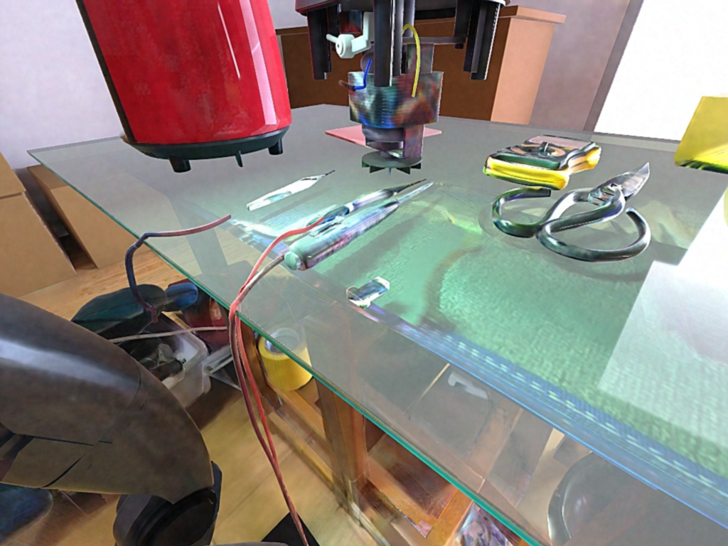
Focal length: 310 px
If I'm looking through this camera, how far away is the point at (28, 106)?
1421 mm.
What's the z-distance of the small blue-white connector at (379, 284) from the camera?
161 mm.
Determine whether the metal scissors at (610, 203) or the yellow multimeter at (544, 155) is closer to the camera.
The metal scissors.
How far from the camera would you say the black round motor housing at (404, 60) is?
265 mm.
